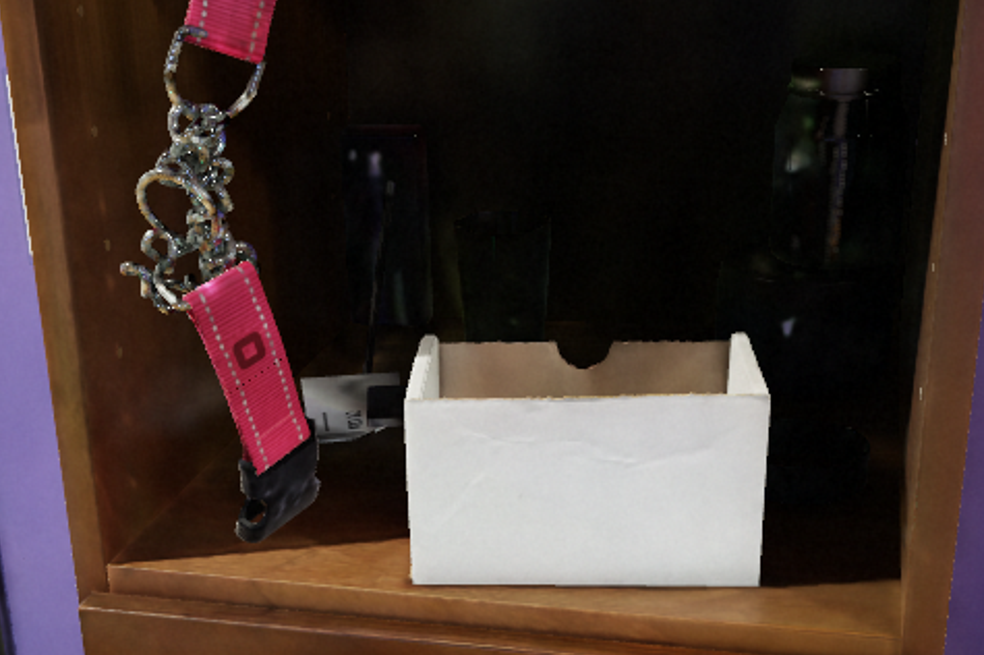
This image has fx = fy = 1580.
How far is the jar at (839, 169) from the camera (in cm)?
81.9
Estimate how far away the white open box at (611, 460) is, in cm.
62.9
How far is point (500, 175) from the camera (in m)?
0.963
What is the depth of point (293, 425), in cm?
53.1
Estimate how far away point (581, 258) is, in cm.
96.9
